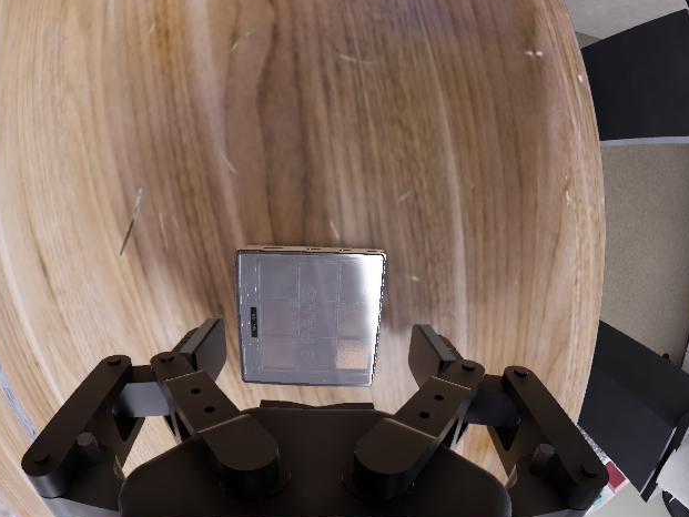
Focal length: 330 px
For the eyeshadow palette @ column 291, row 291, the width is 67 millimeters.
The camera is separated from the eyeshadow palette @ column 291, row 291 by 146 millimeters.
